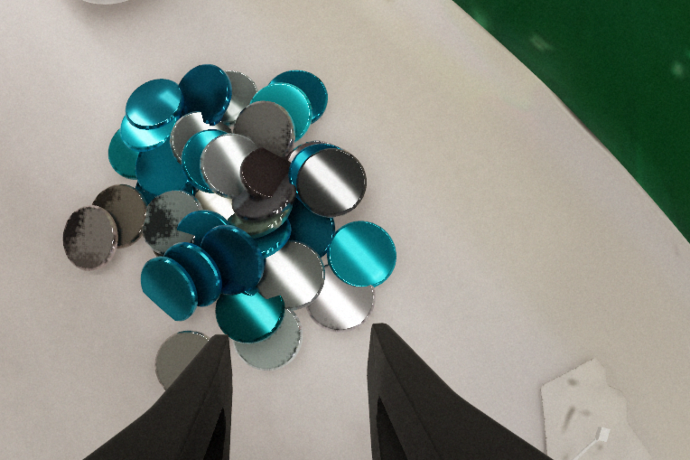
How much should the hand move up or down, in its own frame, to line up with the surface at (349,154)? down 1.1 cm
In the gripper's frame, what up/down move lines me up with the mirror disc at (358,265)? down 4.7 cm
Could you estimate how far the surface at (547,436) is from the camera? ~19.8 cm
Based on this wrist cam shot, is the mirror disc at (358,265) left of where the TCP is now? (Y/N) N
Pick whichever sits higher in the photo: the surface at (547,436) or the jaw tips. the jaw tips
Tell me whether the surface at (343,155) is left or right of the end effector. right
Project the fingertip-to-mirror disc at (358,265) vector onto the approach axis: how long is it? ~9.9 cm
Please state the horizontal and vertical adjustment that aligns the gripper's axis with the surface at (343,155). right 1.9 cm, down 1.2 cm
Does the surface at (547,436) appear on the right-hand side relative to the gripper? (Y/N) Y
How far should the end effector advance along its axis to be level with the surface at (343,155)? ~12.3 cm
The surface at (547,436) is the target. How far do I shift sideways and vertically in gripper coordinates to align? right 10.1 cm, down 9.4 cm
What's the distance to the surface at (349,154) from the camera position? ~22.7 cm
